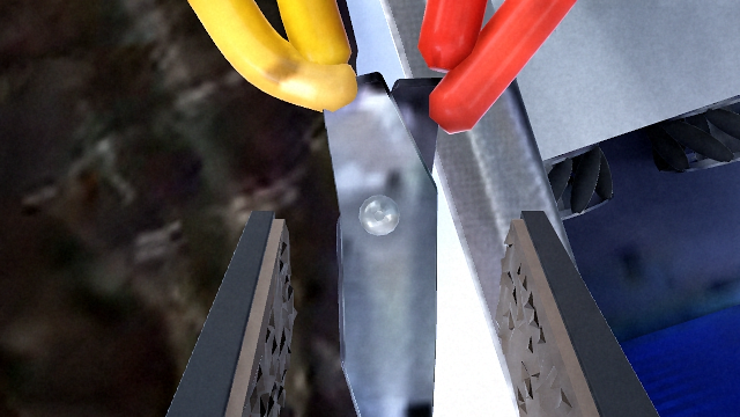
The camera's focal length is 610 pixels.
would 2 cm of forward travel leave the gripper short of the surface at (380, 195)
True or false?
false
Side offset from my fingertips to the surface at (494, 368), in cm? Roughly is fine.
4 cm to the right
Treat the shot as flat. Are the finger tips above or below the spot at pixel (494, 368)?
above
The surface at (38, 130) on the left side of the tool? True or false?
true
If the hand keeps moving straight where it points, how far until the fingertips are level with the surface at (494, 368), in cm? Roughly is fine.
6 cm
